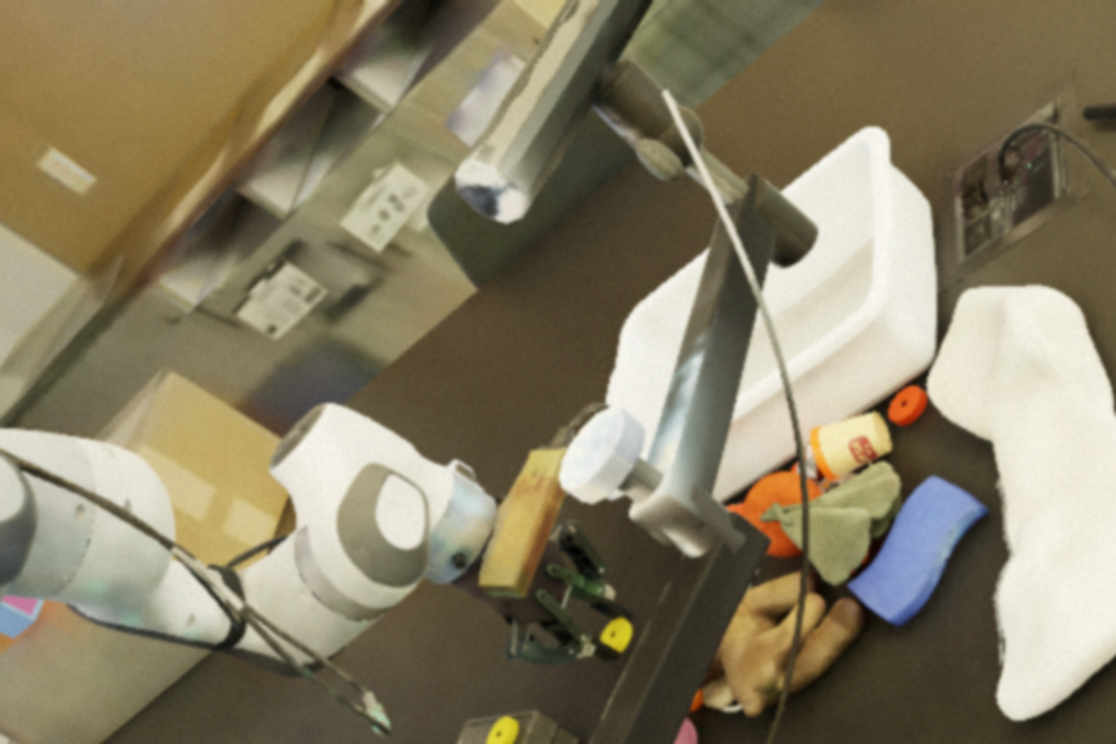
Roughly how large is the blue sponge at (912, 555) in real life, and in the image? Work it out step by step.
Real size ≈ 11.4 cm
Edge pixels: (874, 611), (960, 487)
Size in the image = √((960 - 874)² + (611 - 487)²) = 151 px
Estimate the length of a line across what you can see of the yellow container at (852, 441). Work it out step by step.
Real size ≈ 6.1 cm
Edge pixels: (822, 455), (886, 428)
Size in the image = √((886 - 822)² + (455 - 428)²) = 69 px
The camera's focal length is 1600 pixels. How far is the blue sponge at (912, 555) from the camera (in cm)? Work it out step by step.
Depth = focal length · real size / size in the image = 1600 · 11.4 / 151 = 120.8 cm
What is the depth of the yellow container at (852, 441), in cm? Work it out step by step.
Depth = focal length · real size / size in the image = 1600 · 6.1 / 69 = 141.4 cm
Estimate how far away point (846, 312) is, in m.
1.517
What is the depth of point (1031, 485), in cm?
113.9
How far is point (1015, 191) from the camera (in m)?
1.413
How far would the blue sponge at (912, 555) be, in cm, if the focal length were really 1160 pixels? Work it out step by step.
Depth = focal length · real size / size in the image = 1160 · 11.4 / 151 = 87.6 cm
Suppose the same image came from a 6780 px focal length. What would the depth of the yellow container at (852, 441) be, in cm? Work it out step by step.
Depth = focal length · real size / size in the image = 6780 · 6.1 / 69 = 599.4 cm
